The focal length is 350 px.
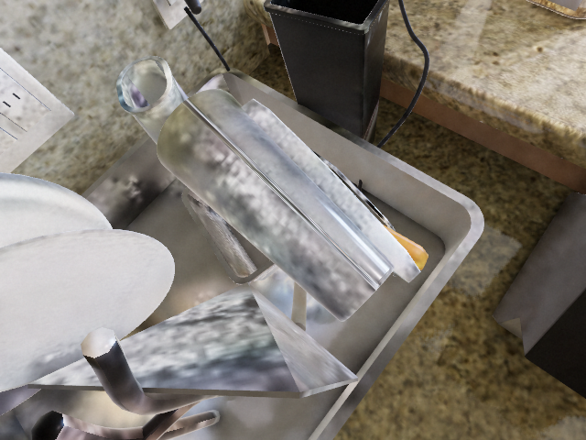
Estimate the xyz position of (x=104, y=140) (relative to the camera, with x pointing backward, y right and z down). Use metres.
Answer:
(-0.457, -0.249, -0.105)

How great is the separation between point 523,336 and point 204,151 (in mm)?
281

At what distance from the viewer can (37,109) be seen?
0.370 m

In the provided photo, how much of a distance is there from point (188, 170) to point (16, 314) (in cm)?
17.8

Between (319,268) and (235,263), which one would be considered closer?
(319,268)

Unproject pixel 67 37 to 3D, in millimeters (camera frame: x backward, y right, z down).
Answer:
(-361, -236, -191)

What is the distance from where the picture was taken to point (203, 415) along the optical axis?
34.8 centimetres

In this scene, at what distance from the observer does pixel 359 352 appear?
381 millimetres

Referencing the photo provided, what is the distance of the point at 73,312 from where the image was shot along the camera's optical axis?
318 mm

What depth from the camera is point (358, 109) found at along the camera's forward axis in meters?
0.376

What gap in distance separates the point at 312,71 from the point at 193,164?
16.3 cm

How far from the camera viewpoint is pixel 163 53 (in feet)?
1.479

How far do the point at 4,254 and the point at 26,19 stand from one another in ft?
0.811

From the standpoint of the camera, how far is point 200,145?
29.5 cm

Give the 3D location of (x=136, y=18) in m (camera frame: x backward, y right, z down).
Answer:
(-0.403, -0.182, -0.235)

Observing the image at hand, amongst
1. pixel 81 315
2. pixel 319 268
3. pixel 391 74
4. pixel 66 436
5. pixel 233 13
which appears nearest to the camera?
pixel 66 436

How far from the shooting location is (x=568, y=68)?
0.346 metres

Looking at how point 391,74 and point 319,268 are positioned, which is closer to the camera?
point 319,268

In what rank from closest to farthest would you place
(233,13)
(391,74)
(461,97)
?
(461,97) → (391,74) → (233,13)

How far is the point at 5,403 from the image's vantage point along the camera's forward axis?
1.078ft

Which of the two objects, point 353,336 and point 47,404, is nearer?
point 353,336

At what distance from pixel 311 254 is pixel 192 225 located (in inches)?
10.47

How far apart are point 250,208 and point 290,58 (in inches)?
7.09
